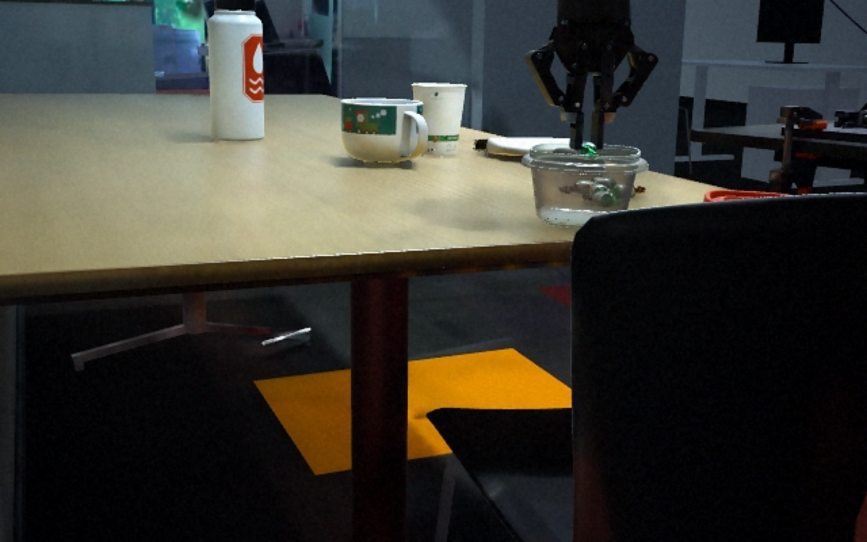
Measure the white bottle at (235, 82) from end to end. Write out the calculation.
Physical span: about 21.5 cm
Opposite edges: (234, 9), (237, 140)
Span in the image = sqrt((237 - 234)^2 + (140 - 9)^2) = 131 px
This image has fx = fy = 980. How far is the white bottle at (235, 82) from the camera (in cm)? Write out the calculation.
Depth = focal length * physical span / span in the image = 980 * 21.5 / 131 = 160.8 cm
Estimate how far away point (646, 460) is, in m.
0.766
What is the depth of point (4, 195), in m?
1.080
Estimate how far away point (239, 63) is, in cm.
163.3
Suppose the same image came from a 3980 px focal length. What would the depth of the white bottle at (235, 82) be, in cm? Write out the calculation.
Depth = focal length * physical span / span in the image = 3980 * 21.5 / 131 = 653.2 cm
